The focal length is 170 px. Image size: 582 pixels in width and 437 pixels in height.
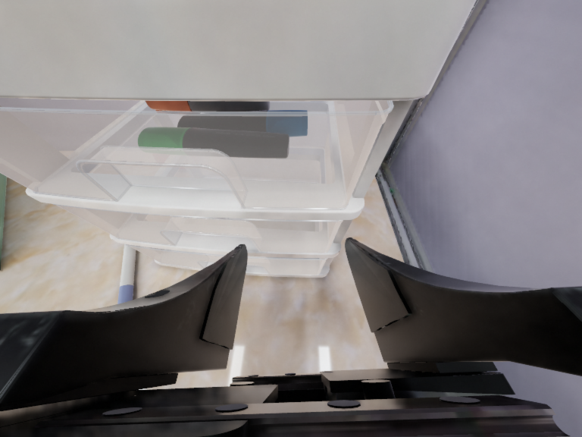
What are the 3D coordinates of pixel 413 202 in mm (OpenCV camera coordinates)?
(234, -30, 326)

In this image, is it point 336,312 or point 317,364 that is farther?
point 336,312

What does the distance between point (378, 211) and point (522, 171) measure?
143 mm

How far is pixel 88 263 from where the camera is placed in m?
0.23

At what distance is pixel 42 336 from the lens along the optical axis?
0.03 metres

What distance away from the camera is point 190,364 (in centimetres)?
6.9

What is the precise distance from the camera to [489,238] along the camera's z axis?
197 millimetres

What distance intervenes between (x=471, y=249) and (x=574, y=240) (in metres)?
0.08

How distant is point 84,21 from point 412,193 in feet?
1.33

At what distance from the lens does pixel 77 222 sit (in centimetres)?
27.2

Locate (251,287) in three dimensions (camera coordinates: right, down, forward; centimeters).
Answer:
(-5.0, 8.6, 21.3)

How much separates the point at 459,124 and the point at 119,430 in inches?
14.79

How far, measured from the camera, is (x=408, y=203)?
33.9cm

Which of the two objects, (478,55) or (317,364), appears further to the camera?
(478,55)

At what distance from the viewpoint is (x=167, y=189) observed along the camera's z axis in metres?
0.12

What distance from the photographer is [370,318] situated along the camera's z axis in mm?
108

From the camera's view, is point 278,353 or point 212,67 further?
point 278,353
